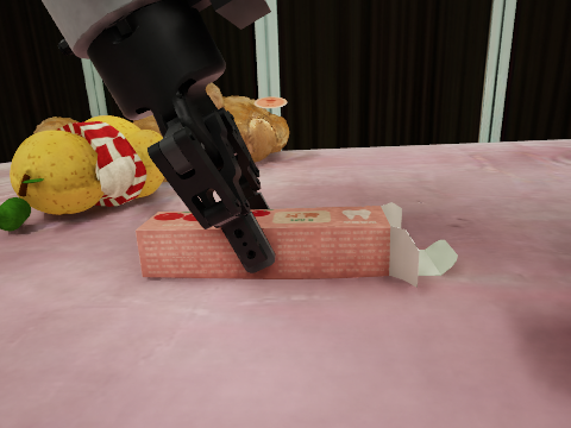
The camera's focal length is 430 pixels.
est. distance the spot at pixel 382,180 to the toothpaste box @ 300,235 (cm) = 29.3
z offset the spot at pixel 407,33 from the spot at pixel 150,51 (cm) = 82.7
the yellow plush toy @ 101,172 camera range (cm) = 40.7
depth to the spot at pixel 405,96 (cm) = 111.6
